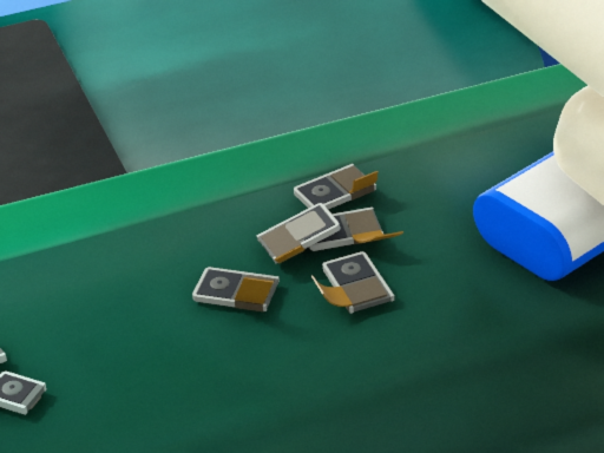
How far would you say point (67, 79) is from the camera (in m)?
0.807

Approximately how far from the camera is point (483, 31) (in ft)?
2.710

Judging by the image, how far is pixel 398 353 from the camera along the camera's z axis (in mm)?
489

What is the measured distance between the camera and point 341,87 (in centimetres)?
79.3

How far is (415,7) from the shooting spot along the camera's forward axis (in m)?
0.848

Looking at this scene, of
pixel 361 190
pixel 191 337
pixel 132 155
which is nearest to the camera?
pixel 191 337

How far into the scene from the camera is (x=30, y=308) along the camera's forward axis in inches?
20.19

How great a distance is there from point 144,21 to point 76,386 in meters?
0.397

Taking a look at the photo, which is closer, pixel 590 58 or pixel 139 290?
pixel 590 58

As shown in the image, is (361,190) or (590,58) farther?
(361,190)

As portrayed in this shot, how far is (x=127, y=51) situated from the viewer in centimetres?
83.1

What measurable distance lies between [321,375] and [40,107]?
344mm

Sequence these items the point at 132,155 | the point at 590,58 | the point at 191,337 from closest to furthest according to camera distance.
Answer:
the point at 590,58 → the point at 191,337 → the point at 132,155

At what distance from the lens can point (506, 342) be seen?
0.490m

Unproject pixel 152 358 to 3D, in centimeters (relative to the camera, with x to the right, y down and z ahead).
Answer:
(-4.3, 3.8, 49.3)

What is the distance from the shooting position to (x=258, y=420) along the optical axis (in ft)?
1.543

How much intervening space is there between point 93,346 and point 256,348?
1.88 inches

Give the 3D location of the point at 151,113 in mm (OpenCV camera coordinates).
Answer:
(-69, -52, 786)

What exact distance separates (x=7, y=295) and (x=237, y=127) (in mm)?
269

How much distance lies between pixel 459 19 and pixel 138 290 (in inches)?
14.32

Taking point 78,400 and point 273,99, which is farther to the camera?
point 273,99

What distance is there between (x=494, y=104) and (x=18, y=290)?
0.177 metres

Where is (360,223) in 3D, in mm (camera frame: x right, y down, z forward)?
(18, -1, 531)
